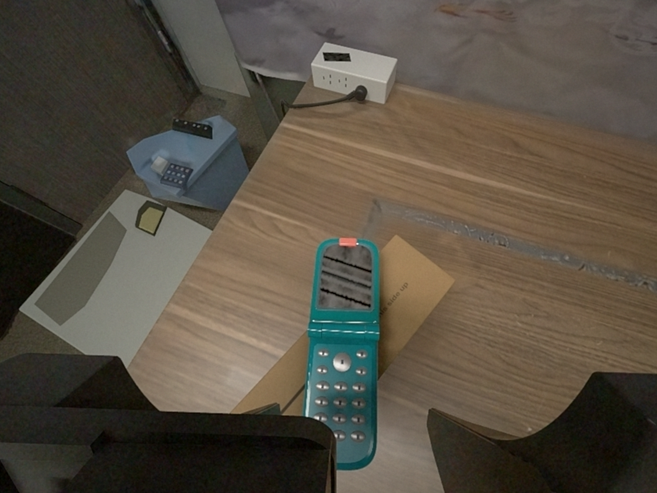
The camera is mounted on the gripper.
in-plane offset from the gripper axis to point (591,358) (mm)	right 285, then down 117
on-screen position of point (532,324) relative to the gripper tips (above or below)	above
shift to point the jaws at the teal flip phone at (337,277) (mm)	left 15, then up 33
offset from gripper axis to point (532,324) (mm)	right 223, then down 88
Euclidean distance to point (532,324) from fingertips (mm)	315
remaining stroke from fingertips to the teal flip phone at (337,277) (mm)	89
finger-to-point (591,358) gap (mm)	356
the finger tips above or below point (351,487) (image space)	above
